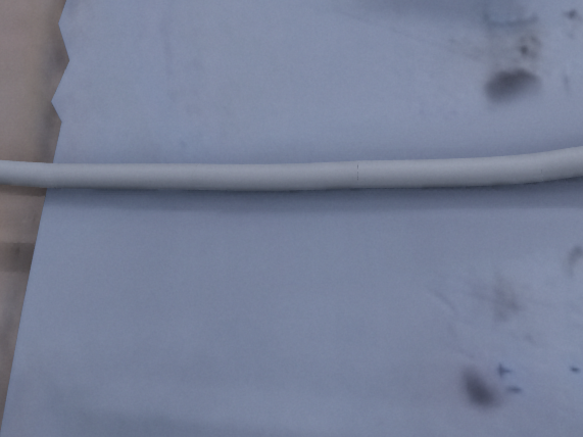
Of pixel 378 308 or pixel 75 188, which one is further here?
pixel 75 188

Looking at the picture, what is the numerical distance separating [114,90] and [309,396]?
116 mm

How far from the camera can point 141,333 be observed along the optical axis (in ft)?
0.691

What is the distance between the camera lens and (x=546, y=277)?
0.619 ft

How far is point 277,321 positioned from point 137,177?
5.9 centimetres

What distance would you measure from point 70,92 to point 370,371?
0.132m

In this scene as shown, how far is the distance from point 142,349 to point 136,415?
1.7 centimetres

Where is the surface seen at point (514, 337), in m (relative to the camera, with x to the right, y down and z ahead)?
(0.054, 0.029, 0.186)

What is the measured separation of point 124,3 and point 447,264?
0.139m

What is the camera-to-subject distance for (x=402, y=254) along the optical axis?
200 millimetres

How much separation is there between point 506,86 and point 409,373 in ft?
0.271

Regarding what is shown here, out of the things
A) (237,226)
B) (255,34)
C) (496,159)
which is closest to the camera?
(496,159)

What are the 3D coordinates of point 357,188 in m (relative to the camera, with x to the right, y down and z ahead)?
(0.018, -0.008, 0.209)

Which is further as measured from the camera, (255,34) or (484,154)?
(255,34)

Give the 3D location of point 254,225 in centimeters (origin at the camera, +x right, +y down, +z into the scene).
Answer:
(-1.0, 0.2, 21.3)

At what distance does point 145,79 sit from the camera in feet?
0.786

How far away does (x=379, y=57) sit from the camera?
221 mm

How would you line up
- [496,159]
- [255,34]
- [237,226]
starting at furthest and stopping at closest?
1. [255,34]
2. [237,226]
3. [496,159]

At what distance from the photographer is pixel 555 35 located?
0.210m

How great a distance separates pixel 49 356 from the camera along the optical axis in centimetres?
21.5

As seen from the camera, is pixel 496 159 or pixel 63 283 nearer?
pixel 496 159

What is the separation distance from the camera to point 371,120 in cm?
21.5

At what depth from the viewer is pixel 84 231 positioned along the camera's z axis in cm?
22.6
